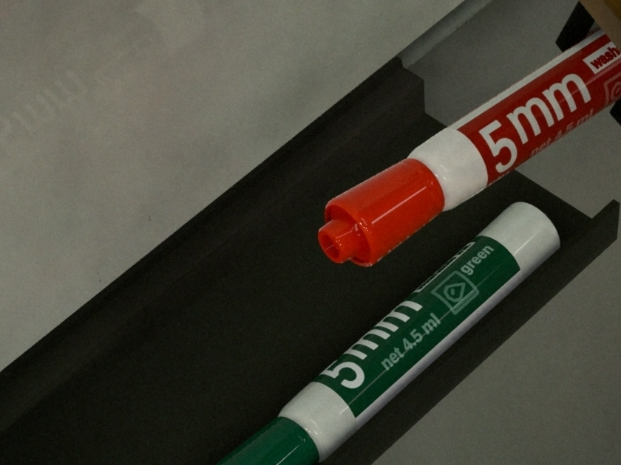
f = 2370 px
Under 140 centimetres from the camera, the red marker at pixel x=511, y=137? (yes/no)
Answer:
Yes
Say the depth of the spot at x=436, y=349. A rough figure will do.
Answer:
Its depth is about 61 centimetres.
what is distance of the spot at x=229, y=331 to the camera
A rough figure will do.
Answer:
63 centimetres or so.
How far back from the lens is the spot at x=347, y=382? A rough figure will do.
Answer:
The camera is 59 centimetres from the spot at x=347, y=382.
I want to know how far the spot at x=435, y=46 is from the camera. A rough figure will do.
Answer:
Maybe 68 centimetres.
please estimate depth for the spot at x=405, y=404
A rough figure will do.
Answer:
It's roughly 60 centimetres from the lens.
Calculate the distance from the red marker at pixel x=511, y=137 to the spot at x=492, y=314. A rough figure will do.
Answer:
Roughly 6 centimetres in a straight line.
